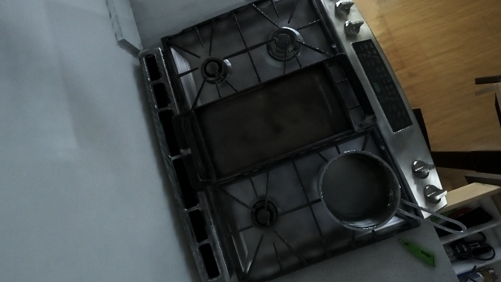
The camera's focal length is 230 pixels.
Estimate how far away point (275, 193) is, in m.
0.689
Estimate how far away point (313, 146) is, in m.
0.601
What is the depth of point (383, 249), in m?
0.617
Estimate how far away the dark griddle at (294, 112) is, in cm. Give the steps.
Actual span ≈ 52.7 cm
Edges: (181, 155), (363, 87)
Span in the image = √((363 − 181)² + (155 − 87)²) = 194 px
Depth = focal length × actual span ÷ span in the image = 230 × 52.7 ÷ 194 = 62.5 cm
